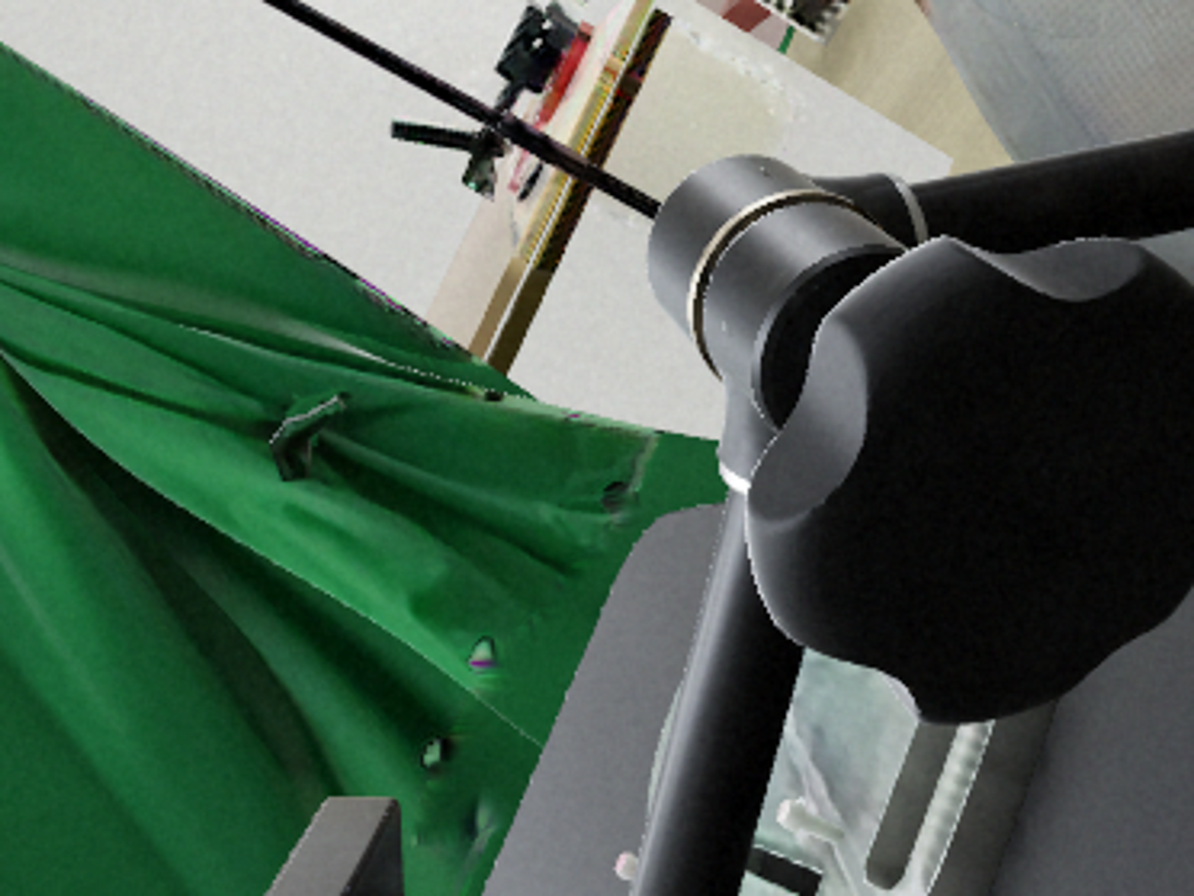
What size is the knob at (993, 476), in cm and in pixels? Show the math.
True size ~ 6.6 cm
Endpoints: (871, 667), (1142, 245)
Apparent size = sqrt((1142 - 871)**2 + (667 - 245)**2) = 502 px
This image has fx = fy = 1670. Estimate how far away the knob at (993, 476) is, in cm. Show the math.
Depth = focal length * true size / apparent size = 1670 * 6.6 / 502 = 22.0 cm
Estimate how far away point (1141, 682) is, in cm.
53.2
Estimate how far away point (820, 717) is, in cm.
66.4
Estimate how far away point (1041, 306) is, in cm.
21.1
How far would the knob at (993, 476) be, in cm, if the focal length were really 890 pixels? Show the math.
Depth = focal length * true size / apparent size = 890 * 6.6 / 502 = 11.7 cm
